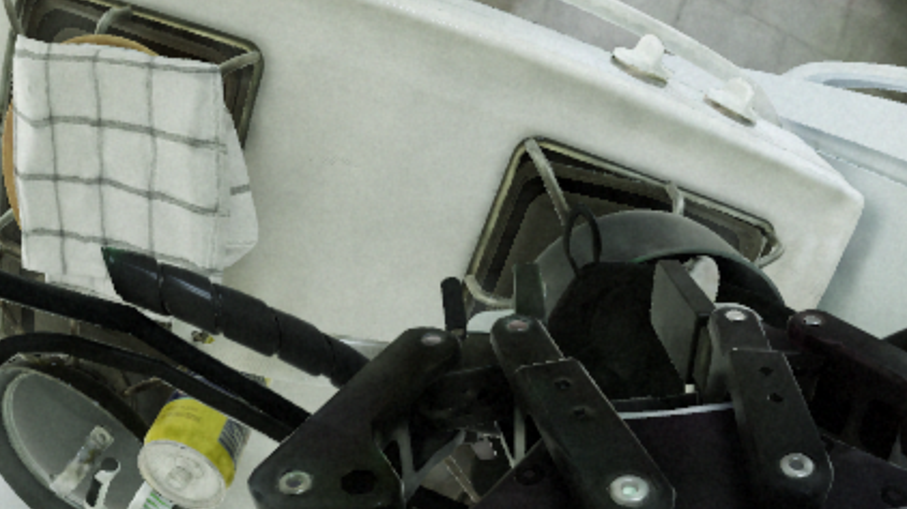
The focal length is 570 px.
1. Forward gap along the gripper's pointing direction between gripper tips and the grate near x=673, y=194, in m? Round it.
0.19 m
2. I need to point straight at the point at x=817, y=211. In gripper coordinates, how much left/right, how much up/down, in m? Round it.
0.23 m right / 0.05 m down
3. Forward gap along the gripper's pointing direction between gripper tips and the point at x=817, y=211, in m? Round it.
0.23 m
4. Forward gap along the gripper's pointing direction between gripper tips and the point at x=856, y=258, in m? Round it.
0.24 m
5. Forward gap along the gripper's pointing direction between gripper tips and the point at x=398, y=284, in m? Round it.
0.21 m
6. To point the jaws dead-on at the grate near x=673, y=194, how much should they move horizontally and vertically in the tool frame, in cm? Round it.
9 cm right / 2 cm down
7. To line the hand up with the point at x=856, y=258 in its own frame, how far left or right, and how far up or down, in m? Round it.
0.29 m right / 0.10 m down
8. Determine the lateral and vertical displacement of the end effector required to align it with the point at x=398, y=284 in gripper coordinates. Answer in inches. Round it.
4 in left / 3 in down
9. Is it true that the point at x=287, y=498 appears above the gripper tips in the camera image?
no
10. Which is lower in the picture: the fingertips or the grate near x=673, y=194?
the fingertips
